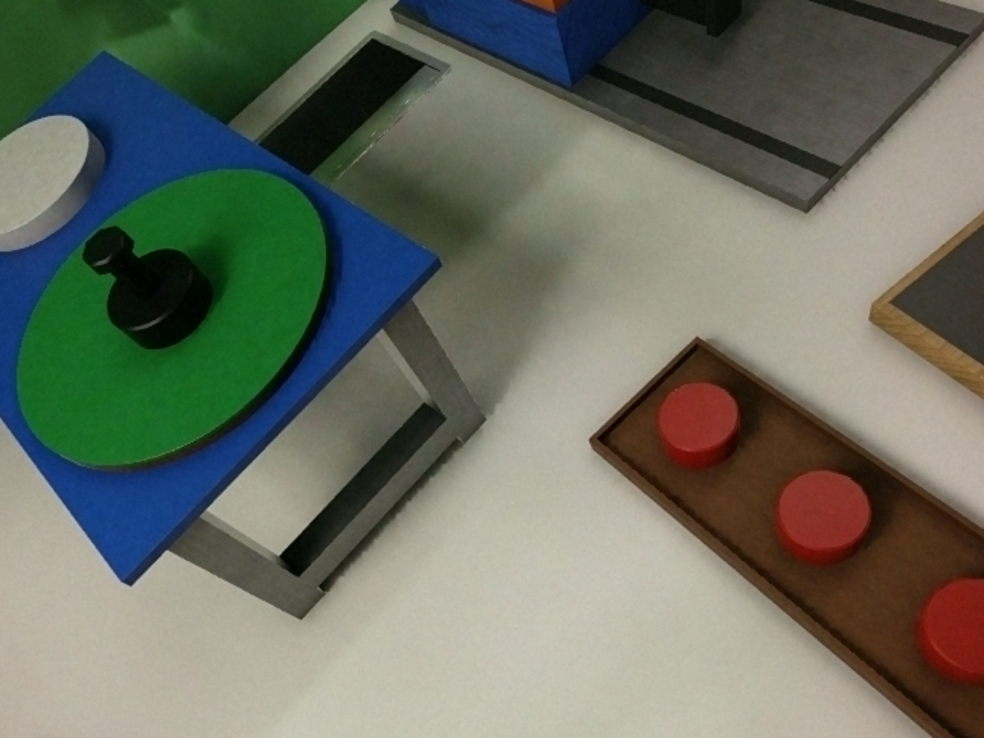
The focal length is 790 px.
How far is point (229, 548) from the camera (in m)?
0.34
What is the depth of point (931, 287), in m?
0.36
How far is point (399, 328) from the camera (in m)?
0.34
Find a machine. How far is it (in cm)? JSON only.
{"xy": [638, 58], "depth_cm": 49.4}
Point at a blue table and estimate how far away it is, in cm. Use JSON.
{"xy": [0, 211], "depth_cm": 41.2}
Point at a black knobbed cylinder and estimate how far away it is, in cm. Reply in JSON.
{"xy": [145, 307], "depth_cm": 32.7}
